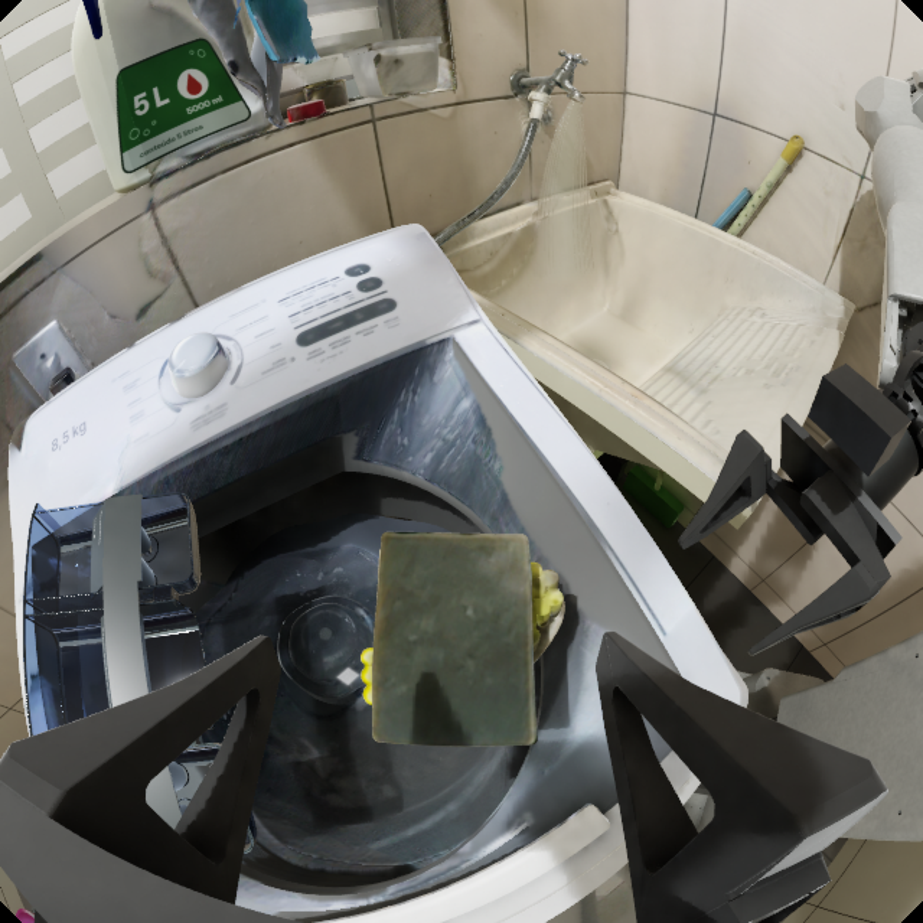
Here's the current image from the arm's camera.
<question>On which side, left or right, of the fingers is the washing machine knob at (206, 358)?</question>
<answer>left</answer>
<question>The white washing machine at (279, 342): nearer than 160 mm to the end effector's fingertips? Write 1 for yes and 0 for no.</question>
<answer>0</answer>
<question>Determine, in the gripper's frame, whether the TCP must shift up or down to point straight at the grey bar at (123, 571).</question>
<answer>down</answer>
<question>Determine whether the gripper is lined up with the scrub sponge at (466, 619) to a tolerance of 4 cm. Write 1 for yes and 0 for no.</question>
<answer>0</answer>
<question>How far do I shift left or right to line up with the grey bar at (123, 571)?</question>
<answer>left 21.4 cm</answer>
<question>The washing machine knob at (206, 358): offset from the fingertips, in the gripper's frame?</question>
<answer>left 21.6 cm, then up 5.3 cm, then forward 26.3 cm</answer>
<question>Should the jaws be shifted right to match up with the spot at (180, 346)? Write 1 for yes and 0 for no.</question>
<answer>0</answer>
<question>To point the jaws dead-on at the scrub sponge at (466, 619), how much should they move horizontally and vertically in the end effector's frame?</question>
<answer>right 1.0 cm, then down 5.9 cm</answer>
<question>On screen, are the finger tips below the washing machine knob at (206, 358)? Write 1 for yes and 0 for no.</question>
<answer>1</answer>
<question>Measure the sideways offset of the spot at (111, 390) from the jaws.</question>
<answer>left 35.1 cm</answer>
